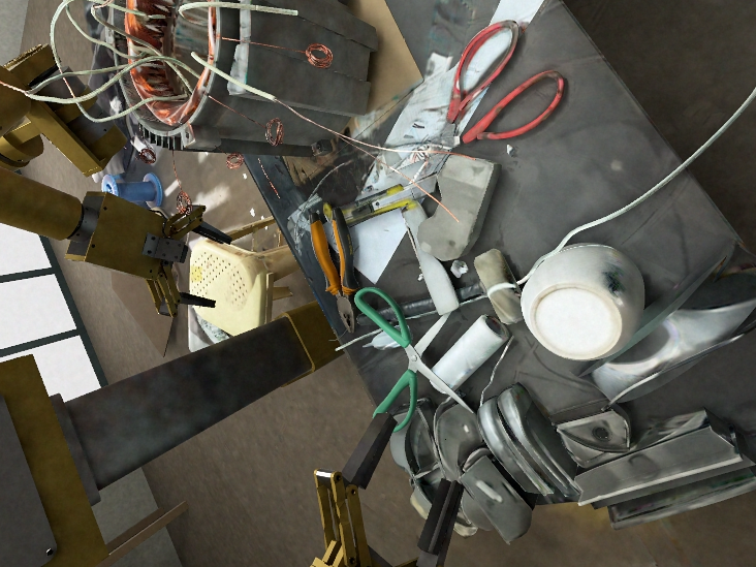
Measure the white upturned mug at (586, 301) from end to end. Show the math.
Real size ~ 9.9 cm
Edges: (544, 260), (627, 342)
Size in the image = sqrt((627 - 544)**2 + (342 - 260)**2) = 117 px
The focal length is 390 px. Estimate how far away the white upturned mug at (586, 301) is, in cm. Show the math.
Depth = focal length * real size / size in the image = 390 * 9.9 / 117 = 33.0 cm
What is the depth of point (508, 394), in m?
0.46
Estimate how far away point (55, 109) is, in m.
0.51
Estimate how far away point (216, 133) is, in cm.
41.9
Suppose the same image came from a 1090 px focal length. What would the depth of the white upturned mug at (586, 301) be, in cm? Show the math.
Depth = focal length * real size / size in the image = 1090 * 9.9 / 117 = 92.2 cm
